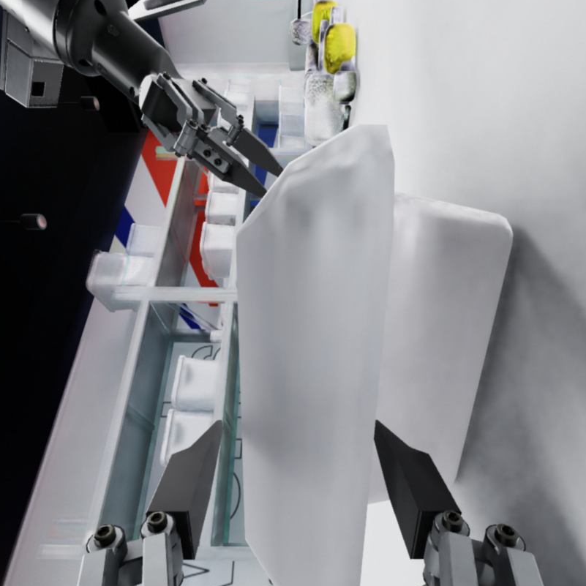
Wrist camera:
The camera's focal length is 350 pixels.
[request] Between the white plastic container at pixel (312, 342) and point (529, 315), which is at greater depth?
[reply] point (529, 315)
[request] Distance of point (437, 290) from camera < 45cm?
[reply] yes
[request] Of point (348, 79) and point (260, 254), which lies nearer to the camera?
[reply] point (260, 254)
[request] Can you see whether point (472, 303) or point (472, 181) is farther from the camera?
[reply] point (472, 181)
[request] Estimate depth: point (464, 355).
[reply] 19.4cm
